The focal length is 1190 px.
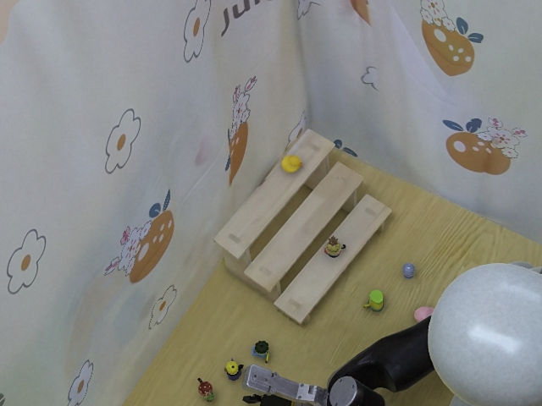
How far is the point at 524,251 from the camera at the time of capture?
2.323 meters

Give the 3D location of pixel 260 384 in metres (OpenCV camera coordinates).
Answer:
(-0.018, 0.300, 1.974)

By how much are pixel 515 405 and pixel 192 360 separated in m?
0.940

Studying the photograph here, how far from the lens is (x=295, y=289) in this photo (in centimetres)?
226.9

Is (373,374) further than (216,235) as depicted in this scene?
No

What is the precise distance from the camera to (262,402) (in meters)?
2.120

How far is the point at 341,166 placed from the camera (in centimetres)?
231.6

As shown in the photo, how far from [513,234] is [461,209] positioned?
0.113 metres

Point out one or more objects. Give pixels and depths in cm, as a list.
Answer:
- red brown green figurine (204, 392): 217.0 cm
- yellow duck figurine (290, 162): 222.6 cm

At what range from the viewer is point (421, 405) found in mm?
2197

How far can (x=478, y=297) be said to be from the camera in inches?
57.36

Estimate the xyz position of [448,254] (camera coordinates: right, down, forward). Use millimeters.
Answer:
(347, 100, 2334)

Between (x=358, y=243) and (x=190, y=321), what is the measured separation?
1.175 ft

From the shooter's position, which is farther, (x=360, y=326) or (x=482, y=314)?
(x=360, y=326)

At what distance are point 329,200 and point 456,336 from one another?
85.7cm

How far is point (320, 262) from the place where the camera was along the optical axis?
2290 millimetres

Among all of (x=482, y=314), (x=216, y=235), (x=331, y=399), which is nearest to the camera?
(x=482, y=314)

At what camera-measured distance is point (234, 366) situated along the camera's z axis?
220.6 cm
